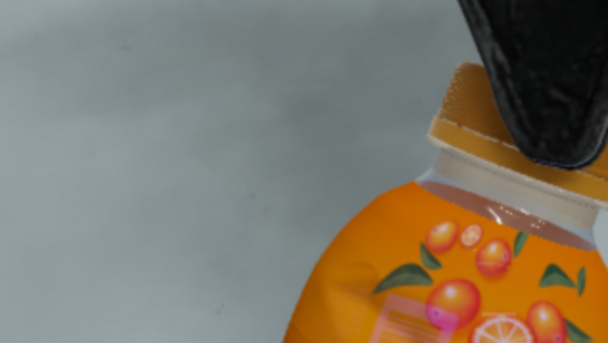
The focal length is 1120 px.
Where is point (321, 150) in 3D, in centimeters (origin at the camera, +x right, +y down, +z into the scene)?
(0.6, -0.7, 36.8)

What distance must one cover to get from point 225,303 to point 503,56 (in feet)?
0.572

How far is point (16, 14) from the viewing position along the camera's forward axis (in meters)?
0.394

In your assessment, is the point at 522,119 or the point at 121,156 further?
the point at 121,156

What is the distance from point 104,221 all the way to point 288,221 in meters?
0.060

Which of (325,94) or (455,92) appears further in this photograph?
(325,94)

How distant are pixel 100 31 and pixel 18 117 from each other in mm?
41

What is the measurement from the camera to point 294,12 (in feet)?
1.271

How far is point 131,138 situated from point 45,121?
3.1cm

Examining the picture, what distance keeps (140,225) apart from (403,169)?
3.41 inches

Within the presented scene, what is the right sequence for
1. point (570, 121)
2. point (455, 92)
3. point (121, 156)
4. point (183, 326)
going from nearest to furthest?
point (570, 121) < point (455, 92) < point (183, 326) < point (121, 156)

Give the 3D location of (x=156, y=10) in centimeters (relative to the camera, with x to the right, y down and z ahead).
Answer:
(-5.2, -5.6, 39.1)

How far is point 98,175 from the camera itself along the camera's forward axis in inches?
14.53

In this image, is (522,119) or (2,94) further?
(2,94)

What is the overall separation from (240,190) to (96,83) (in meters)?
0.064

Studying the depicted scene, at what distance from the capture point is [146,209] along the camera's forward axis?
0.364 metres

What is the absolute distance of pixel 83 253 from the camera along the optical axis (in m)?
0.359

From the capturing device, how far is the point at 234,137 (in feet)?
1.218

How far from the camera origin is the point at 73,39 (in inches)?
15.30

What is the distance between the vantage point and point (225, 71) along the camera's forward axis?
0.380 meters

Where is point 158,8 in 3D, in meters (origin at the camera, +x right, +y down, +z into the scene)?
(-0.051, -0.057, 0.391)

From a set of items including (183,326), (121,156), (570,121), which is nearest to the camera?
(570,121)

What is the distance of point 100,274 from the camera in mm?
356
